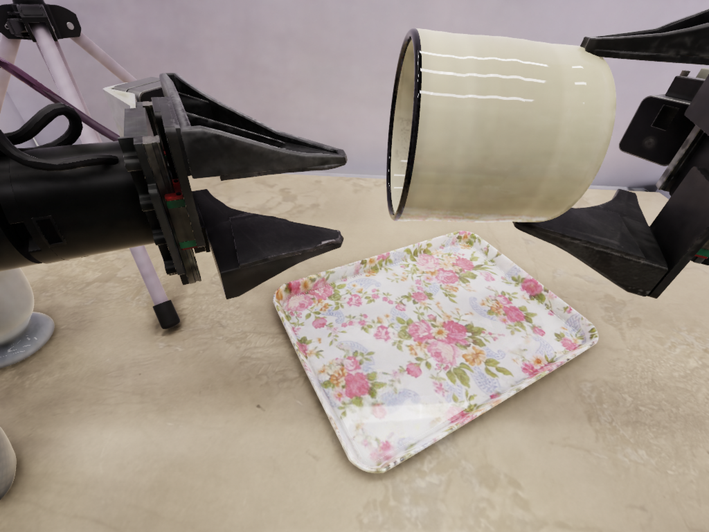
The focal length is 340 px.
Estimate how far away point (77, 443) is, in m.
0.26
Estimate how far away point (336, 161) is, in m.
0.18
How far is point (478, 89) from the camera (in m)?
0.13
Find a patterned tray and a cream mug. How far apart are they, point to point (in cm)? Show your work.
Patterned tray: pixel (408, 320), depth: about 37.0 cm
Cream mug: pixel (464, 118), depth: about 13.4 cm
Gap across the image: about 11.8 cm
Depth gap = 37.0 - 13.4 = 23.6 cm
Straight-line distance = sqrt(gap across the image^2 + depth gap^2) = sqrt(11.8^2 + 23.6^2) = 26.4 cm
